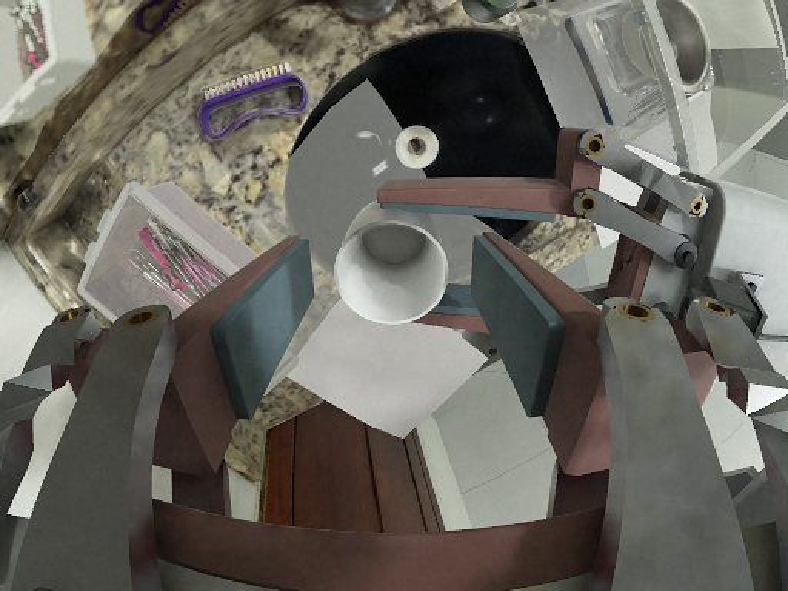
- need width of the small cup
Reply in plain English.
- The small cup is roughly 0.038 metres across.
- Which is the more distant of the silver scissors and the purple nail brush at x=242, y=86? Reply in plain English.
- Measured from the camera, the farther of the silver scissors and the purple nail brush at x=242, y=86 is the silver scissors.
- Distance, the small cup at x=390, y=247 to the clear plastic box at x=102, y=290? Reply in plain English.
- The 3D distance between the small cup at x=390, y=247 and the clear plastic box at x=102, y=290 comes to 0.307 metres.
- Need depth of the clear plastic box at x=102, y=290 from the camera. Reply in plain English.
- Looking through the camera, the clear plastic box at x=102, y=290 is about 0.263 metres away.
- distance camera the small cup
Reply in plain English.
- The distance between the lens and the small cup is 0.152 metres.
